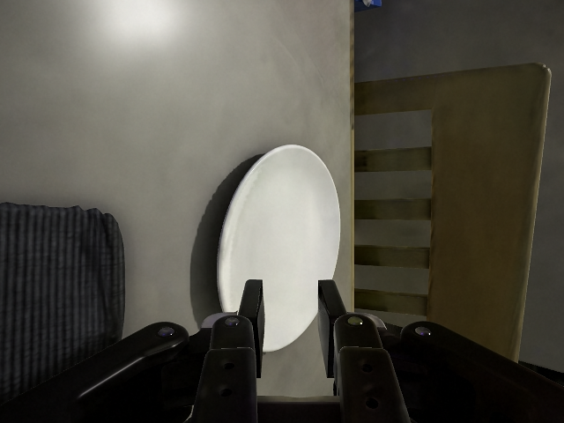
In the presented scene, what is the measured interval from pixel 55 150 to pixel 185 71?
0.246 ft

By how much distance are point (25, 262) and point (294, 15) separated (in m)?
0.218

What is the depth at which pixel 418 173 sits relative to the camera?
1137 millimetres

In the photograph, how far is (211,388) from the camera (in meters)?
0.076

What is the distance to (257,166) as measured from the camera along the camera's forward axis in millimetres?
220

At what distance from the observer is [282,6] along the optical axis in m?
0.245

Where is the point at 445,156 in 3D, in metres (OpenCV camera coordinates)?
(0.170, -0.057, 0.395)

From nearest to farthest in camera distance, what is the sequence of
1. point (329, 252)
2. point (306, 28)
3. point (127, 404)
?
point (127, 404)
point (306, 28)
point (329, 252)

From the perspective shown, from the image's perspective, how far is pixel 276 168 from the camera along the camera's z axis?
244 mm

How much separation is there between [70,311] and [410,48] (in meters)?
1.151

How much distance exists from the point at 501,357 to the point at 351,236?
0.273 meters

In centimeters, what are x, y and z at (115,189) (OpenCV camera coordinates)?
(-7.3, -0.9, 16.6)

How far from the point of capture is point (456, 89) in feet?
1.195

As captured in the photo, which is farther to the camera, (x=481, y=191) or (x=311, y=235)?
(x=481, y=191)

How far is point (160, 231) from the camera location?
0.614ft

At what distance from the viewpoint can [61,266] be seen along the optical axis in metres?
0.147

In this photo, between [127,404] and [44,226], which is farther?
[44,226]
